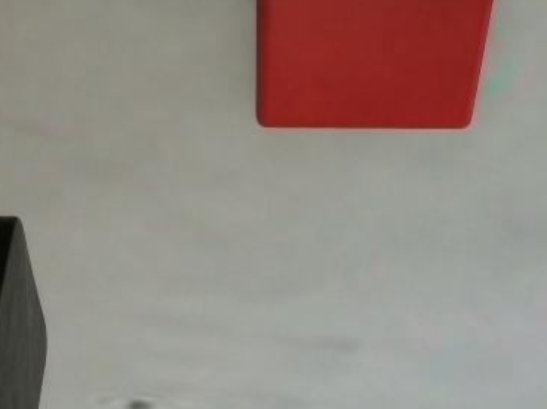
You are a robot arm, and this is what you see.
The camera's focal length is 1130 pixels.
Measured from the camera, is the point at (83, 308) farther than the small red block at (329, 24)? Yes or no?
yes

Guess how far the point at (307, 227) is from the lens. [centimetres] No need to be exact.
approx. 21 cm

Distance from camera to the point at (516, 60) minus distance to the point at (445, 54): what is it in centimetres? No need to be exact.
approx. 4 cm

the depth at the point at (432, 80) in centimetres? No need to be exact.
approx. 15 cm

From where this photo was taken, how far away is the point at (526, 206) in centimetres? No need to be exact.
approx. 21 cm

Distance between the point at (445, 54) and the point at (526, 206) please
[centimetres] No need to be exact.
approx. 7 cm

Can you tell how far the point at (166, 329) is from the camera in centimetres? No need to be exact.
approx. 23 cm

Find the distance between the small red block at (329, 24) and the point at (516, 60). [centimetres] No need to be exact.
approx. 5 cm

